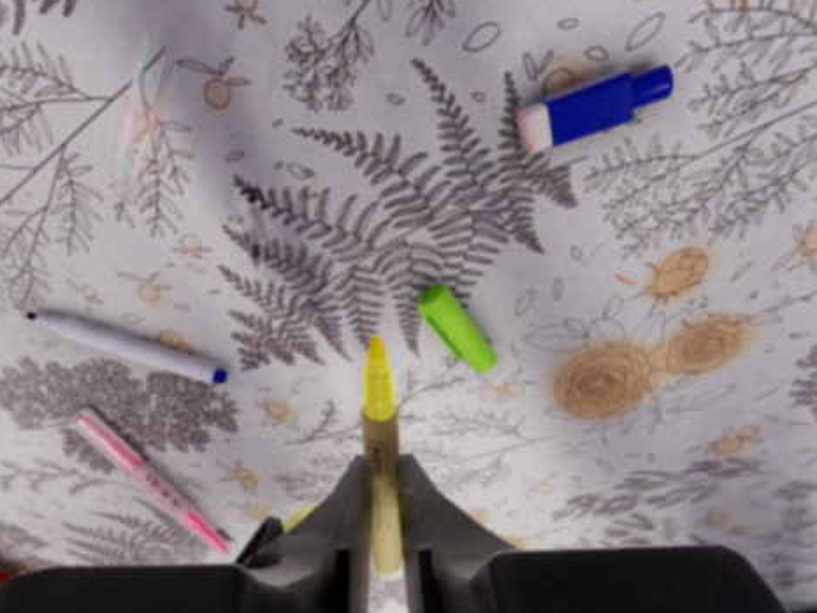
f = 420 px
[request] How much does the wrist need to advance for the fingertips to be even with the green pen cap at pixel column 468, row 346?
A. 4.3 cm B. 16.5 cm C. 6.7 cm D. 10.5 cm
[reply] A
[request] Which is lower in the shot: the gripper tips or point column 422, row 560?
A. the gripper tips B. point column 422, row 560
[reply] B
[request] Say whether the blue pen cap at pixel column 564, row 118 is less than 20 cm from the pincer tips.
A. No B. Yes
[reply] B
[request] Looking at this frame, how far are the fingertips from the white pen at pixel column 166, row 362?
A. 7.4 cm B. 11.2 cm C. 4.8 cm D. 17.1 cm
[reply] B
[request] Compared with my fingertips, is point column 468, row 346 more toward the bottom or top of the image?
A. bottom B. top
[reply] B
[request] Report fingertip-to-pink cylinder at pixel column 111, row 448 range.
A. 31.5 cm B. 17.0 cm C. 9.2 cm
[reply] B
